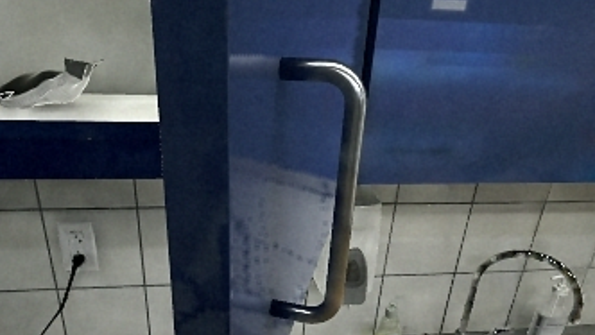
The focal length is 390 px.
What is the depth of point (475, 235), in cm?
102.1
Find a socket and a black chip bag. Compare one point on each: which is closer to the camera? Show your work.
Socket: pixel (83, 240), depth ≈ 88.1 cm
Black chip bag: pixel (38, 85), depth ≈ 53.1 cm
Comparison: 53.1 < 88.1
Answer: black chip bag
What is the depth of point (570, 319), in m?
0.883
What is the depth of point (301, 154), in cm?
19.7
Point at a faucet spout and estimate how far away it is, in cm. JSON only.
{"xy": [567, 274], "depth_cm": 86.1}
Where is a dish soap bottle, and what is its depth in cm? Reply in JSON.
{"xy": [388, 330], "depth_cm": 98.0}
